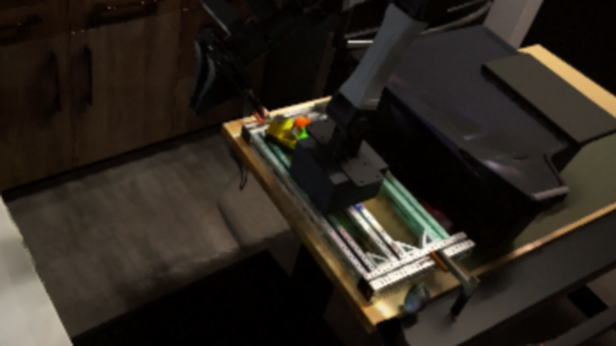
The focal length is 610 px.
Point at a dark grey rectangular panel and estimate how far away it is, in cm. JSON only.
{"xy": [576, 126], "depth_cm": 133.9}
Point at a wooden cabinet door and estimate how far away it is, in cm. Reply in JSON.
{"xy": [130, 114], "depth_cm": 218.1}
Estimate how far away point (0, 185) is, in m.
2.044
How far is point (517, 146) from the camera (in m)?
1.291
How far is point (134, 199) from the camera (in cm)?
223.7
